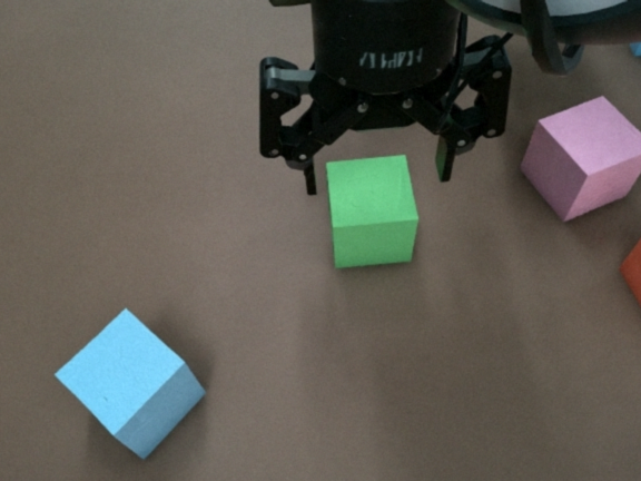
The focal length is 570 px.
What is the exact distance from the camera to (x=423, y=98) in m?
0.332

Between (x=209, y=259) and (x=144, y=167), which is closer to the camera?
(x=209, y=259)

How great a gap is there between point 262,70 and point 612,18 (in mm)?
238

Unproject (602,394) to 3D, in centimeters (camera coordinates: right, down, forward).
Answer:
(19.0, 10.4, 39.5)

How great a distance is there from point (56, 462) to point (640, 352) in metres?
0.412

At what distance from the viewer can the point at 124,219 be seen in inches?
19.47

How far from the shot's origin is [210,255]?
1.543 feet

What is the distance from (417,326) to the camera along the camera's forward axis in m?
0.428

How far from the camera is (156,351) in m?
0.362

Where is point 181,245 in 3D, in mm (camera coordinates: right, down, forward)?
(-116, 4, 477)

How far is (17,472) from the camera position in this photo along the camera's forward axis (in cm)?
38.5

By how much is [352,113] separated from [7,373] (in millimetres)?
320

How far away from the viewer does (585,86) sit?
0.550 meters

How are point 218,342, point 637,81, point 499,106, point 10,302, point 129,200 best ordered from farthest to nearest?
point 637,81, point 129,200, point 10,302, point 218,342, point 499,106

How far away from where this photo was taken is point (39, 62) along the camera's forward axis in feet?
2.013

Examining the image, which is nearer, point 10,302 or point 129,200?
point 10,302

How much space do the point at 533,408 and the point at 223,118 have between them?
36.9 cm

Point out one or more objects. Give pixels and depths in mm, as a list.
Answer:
- green block (371, 226): 411 mm
- pink block (595, 154): 430 mm
- light blue block (140, 385): 350 mm
